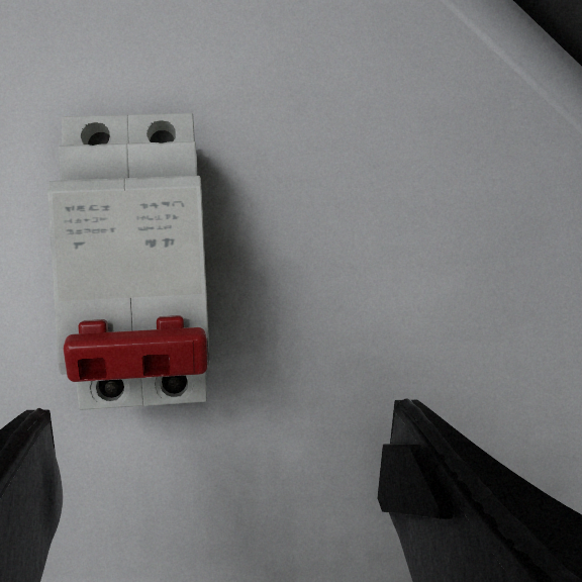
The real-world length of the white circuit breaker comes to approximately 7.5 cm.
For the white circuit breaker, the width is 3.4 cm.
The white circuit breaker appears at a camera distance of 15.1 cm.
